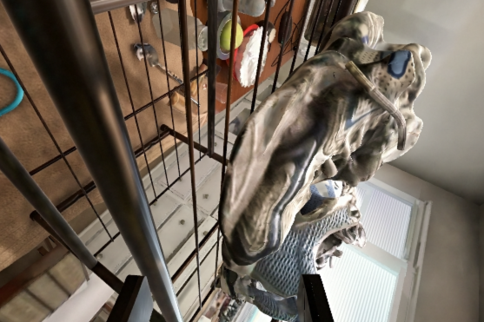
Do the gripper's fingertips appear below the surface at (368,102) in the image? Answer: Yes.
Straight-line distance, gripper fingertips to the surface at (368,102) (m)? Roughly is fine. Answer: I'd put it at 0.13 m.
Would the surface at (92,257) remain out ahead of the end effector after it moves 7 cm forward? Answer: Yes
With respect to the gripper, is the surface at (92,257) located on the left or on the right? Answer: Left, I think.
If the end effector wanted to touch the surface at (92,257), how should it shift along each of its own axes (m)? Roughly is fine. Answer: It's 0.20 m left, 0.20 m down and 0.17 m forward in the gripper's frame.
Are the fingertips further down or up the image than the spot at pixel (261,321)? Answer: In the image, the fingertips appear further up.
